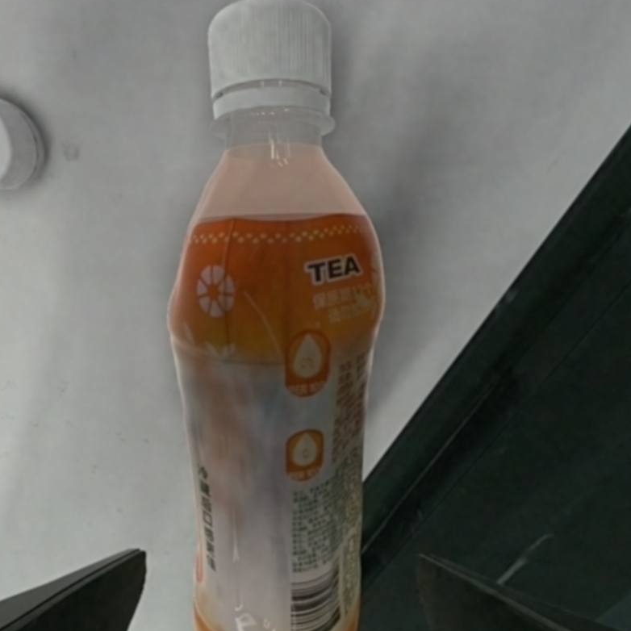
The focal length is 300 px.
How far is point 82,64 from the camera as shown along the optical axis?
8.5 centimetres

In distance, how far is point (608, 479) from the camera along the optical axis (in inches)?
6.94

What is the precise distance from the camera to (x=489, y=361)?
16.2cm

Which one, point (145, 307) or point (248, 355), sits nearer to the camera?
point (248, 355)

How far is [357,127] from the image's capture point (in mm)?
106

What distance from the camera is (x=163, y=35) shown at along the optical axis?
0.09m

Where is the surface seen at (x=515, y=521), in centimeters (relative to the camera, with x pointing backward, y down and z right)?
(-18.2, 10.1, 9.6)

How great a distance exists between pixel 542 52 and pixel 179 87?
0.403 ft

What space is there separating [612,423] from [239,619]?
174mm

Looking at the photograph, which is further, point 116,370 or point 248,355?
point 116,370

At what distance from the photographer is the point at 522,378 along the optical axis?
159mm

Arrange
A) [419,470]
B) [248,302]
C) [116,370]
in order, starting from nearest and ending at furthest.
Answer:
[248,302]
[116,370]
[419,470]

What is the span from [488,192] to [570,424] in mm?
112

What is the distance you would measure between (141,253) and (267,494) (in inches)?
3.80

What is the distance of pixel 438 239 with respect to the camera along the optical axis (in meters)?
0.13

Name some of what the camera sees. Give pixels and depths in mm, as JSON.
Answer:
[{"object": "orange bottle", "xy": [246, 378], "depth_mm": 66}]

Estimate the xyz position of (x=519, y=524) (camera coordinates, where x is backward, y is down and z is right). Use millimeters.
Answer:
(-183, 103, 98)

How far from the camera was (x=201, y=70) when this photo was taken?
0.09m
